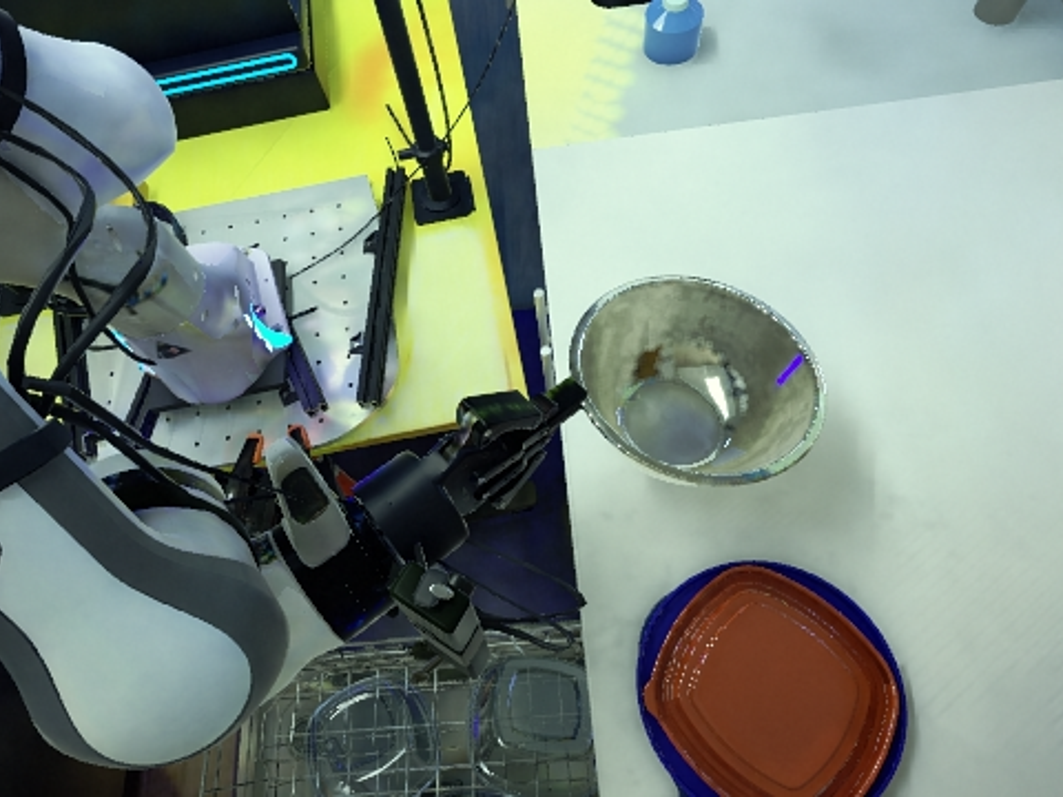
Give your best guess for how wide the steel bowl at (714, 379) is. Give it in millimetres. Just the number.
184
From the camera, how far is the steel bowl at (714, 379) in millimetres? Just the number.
596
